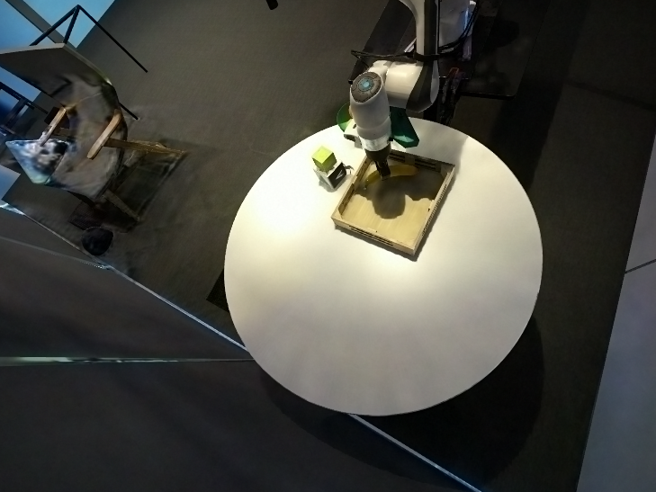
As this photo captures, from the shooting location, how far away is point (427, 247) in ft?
2.833

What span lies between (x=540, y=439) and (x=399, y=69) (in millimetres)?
1501

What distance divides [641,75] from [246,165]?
97.31 inches

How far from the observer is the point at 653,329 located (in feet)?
3.362

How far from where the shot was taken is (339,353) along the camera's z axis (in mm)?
830

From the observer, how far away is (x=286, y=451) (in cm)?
82.0

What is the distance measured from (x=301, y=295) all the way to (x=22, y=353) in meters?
0.700

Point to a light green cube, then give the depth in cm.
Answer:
(328, 160), 93.5 cm

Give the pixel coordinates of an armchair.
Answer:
(104,145)

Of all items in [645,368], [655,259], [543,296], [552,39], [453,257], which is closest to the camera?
[453,257]

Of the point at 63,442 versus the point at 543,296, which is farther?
the point at 543,296

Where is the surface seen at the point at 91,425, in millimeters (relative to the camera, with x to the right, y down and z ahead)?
(-476, 361, 572)

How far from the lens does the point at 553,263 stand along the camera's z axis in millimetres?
1414

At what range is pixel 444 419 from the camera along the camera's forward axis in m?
1.319

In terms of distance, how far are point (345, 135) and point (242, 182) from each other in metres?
1.558

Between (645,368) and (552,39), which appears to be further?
(552,39)

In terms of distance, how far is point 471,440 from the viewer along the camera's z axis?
1.266m

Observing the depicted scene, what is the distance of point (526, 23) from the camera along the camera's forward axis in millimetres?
1005

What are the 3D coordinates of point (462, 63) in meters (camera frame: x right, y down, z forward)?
(0.469, -0.636, 1.007)
